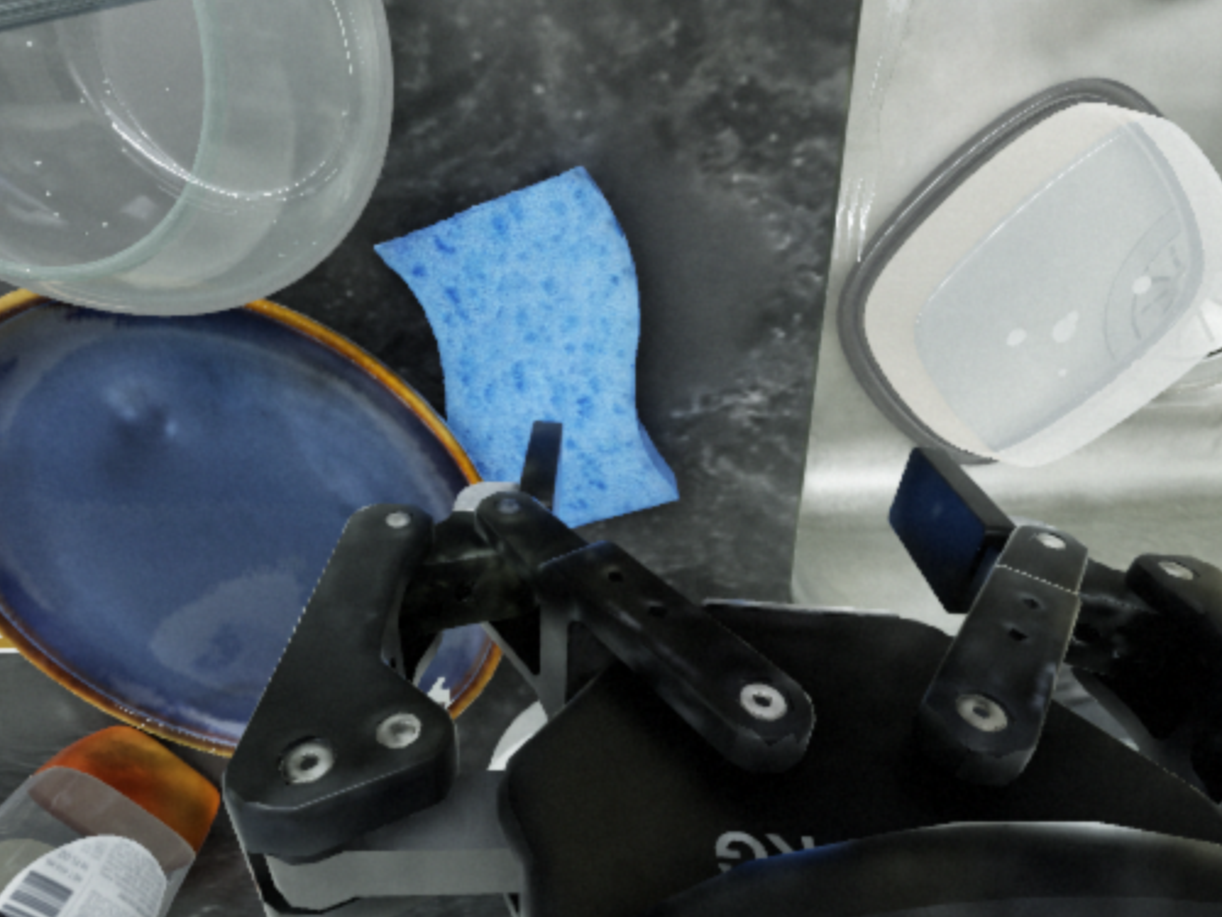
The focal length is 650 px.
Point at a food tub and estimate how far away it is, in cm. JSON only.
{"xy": [1047, 299], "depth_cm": 31.0}
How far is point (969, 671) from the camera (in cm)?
8.0
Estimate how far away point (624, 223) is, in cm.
21.7
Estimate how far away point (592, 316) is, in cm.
21.1
